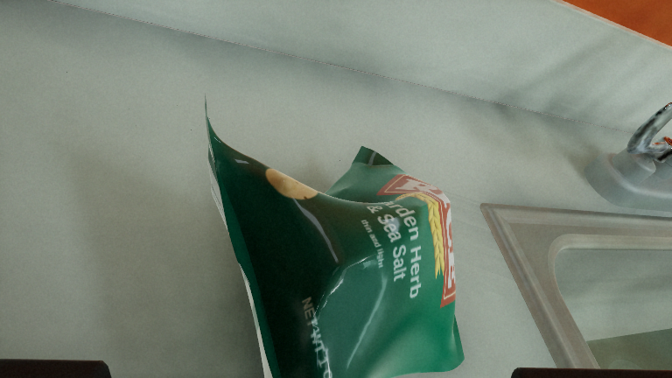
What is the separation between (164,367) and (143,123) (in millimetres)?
128

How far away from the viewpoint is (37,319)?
159 mm

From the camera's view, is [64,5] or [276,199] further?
[64,5]

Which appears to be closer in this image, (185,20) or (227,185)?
(227,185)

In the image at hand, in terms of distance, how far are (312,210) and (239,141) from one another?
0.412 feet

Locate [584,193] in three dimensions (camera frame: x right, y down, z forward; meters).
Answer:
(0.227, 0.004, 0.395)

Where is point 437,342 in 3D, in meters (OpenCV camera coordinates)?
(0.042, 0.063, 0.178)

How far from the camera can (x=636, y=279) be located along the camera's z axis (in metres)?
0.47

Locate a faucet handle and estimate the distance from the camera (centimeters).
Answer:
(650, 129), 31.0 centimeters

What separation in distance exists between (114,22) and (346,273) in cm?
23.6

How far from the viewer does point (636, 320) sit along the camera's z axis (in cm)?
49.5

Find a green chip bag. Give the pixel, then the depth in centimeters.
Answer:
(367, 277), 13.8 centimeters

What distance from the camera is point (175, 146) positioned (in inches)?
9.16

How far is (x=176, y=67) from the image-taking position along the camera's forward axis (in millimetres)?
269

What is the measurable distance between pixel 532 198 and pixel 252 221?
27.7cm

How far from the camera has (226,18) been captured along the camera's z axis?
293mm

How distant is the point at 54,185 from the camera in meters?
0.19

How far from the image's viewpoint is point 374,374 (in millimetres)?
149

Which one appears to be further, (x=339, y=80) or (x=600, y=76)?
(x=600, y=76)
